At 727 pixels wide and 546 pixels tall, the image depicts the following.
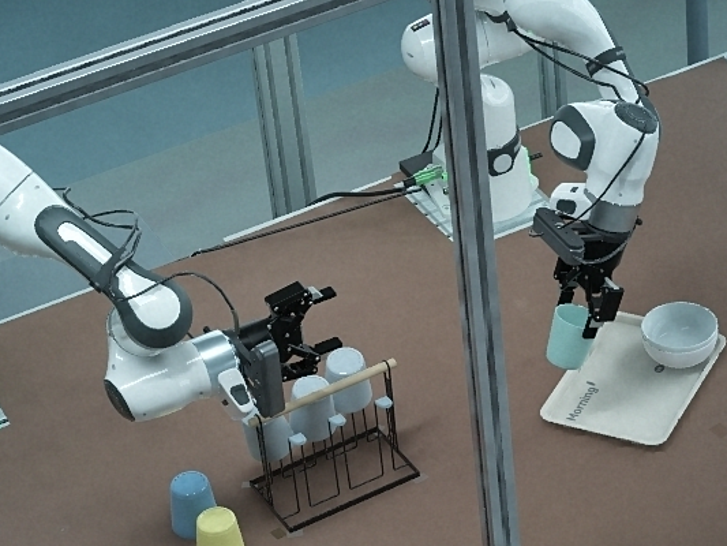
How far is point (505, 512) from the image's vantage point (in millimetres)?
3682

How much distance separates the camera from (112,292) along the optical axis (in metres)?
3.769

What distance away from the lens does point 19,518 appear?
4213 mm

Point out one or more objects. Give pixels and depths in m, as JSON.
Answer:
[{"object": "white round container", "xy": [685, 346], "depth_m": 4.363}, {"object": "black wire cup rack", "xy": [389, 401], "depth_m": 4.096}, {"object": "yellow cup", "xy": [210, 542], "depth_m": 4.030}, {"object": "mint green cup", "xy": [569, 348], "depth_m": 4.143}]

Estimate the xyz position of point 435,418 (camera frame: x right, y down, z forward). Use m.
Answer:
(0.114, 0.229, 4.309)

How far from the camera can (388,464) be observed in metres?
4.229

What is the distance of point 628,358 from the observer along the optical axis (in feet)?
14.362

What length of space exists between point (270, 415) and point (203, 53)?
0.916 meters

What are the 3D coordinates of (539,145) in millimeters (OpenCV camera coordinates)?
(316, -229, 4905)

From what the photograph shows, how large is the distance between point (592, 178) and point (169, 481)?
2.683 feet

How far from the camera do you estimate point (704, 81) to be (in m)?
5.023

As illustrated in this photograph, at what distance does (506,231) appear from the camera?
185.24 inches

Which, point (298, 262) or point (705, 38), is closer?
point (298, 262)

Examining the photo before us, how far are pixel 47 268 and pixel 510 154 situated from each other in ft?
3.946

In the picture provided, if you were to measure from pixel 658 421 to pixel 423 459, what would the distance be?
0.370 metres

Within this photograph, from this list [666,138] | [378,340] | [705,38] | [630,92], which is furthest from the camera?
[705,38]

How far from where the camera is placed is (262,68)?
4887mm
